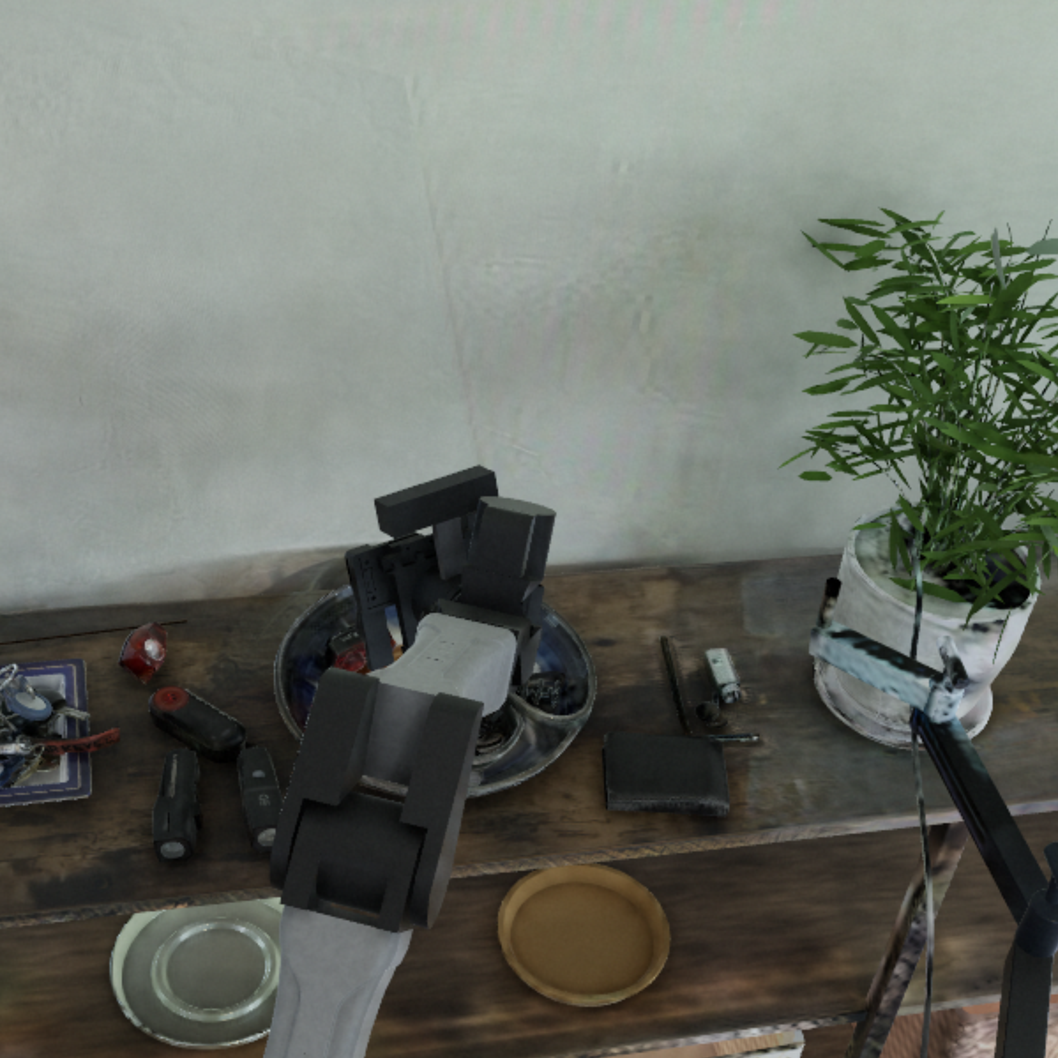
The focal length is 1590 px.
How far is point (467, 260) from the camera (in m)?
1.353
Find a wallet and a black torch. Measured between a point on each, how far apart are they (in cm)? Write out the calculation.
Wallet: at (650, 772), depth ~ 135.9 cm
Black torch: at (260, 763), depth ~ 131.6 cm
Difference across the image ~ 32.7 cm
Depth difference = 135.9 - 131.6 = 4.3 cm
Total distance = sqrt(difference across the image**2 + depth difference**2) = sqrt(32.7**2 + 4.3**2) = 33.0 cm
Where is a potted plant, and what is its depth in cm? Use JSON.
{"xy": [1002, 594], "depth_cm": 137.4}
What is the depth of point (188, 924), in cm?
162.5
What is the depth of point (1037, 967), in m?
0.885
